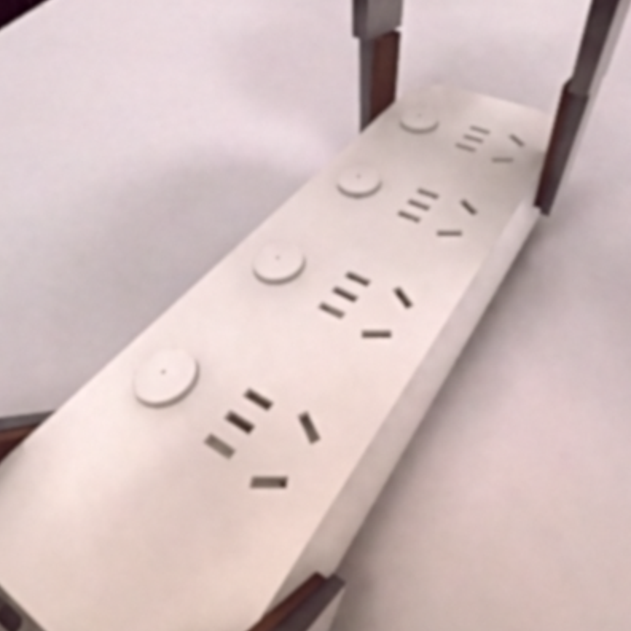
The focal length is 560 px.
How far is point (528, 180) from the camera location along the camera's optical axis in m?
0.173

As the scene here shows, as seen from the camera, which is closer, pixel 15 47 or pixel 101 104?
pixel 101 104

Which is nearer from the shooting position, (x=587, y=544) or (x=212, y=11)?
(x=587, y=544)

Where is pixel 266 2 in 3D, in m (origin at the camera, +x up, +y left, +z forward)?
(0.216, 0.034, 0.358)

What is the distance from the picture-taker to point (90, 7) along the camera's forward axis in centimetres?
37.4

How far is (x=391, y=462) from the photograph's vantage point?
15.2cm

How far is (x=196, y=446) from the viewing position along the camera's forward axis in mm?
134

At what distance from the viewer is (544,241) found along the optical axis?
20.0 cm

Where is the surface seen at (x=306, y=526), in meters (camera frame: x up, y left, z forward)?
(-0.039, 0.000, 0.120)

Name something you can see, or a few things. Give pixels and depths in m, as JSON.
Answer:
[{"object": "white power strip", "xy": [227, 446], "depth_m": 0.136}]

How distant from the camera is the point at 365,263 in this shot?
0.524 feet

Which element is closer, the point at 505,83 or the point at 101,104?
the point at 505,83

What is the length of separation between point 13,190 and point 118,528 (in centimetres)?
18.3

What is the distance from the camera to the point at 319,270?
0.161 meters

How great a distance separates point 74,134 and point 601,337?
252 mm

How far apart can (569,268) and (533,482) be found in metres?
0.079

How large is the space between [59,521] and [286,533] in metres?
0.045

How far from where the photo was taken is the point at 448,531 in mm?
148
